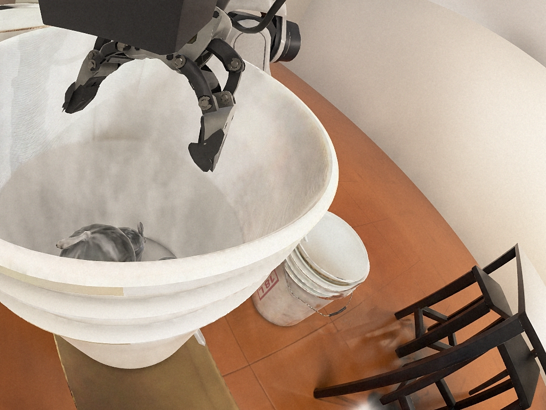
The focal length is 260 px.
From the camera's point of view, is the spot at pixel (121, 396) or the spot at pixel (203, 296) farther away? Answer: The spot at pixel (121, 396).
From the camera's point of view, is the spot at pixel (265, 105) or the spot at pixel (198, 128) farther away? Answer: The spot at pixel (198, 128).
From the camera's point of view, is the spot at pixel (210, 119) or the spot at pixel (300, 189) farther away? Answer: The spot at pixel (300, 189).
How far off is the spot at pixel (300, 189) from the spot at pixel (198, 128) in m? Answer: About 0.193 m.
